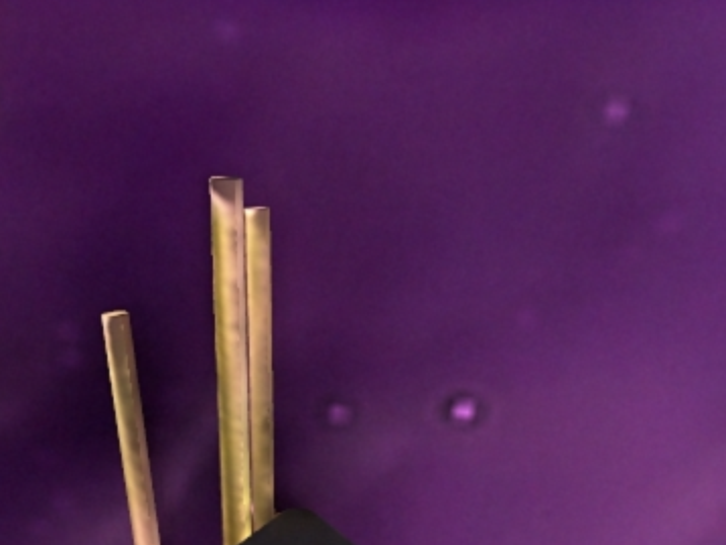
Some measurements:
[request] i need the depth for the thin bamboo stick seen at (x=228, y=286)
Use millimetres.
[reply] That's 120 mm.
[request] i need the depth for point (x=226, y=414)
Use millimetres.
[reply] That's 125 mm.
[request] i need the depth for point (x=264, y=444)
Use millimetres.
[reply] That's 126 mm.
